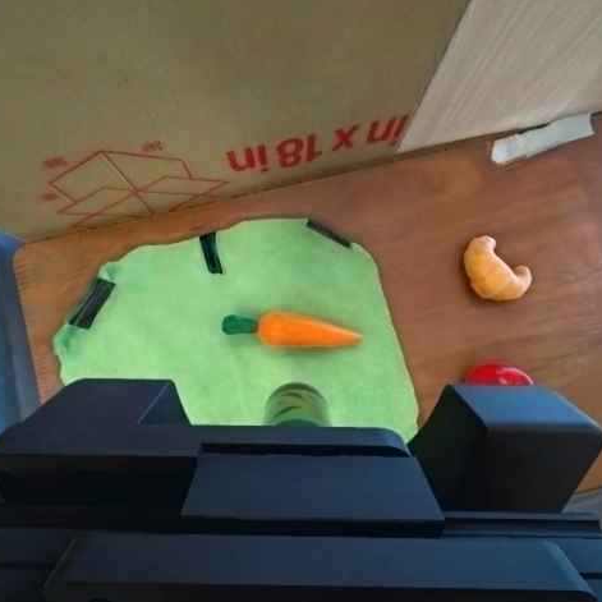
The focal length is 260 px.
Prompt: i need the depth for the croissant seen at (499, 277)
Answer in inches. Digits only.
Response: 9.0

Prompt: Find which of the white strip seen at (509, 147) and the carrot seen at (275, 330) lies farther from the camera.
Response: white strip

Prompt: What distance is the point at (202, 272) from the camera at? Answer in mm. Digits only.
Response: 238

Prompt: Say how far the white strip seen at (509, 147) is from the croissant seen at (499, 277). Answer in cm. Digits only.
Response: 13.8

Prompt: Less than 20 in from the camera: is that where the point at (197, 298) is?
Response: Yes

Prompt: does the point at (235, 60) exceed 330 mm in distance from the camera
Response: No

